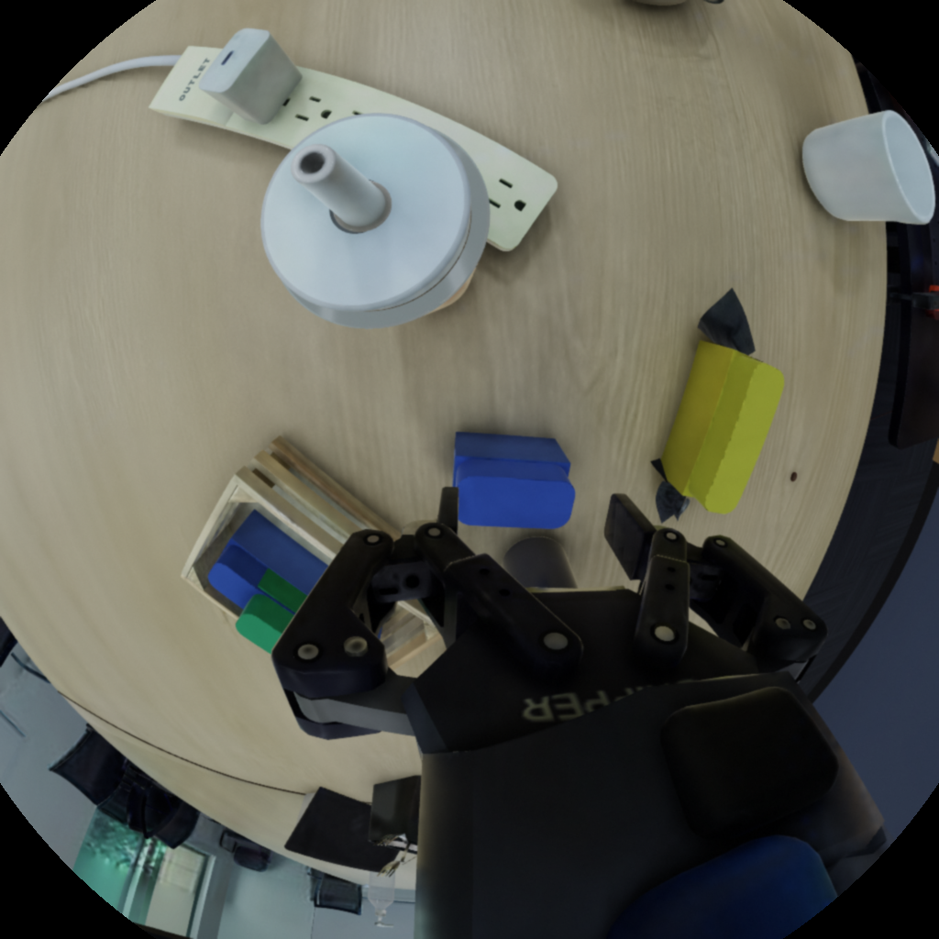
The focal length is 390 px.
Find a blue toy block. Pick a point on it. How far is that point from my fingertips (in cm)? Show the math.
Where the fingertips would meet: at (532, 503), depth ~ 17.2 cm
Blue toy block: at (526, 486), depth ~ 18.7 cm
Forward = object depth - fingertip depth = 18.7 - 17.2 = 1.5 cm
Right of the fingertips ~ 0.0 cm
Down from the fingertips ~ -0.7 cm
Distance = sqrt(forward**2 + right**2 + down**2) = sqrt(1.5**2 + 0.0**2 + (-0.7)**2) = 1.7 cm
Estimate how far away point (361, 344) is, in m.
0.212
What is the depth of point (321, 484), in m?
0.234
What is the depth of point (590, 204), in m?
0.179
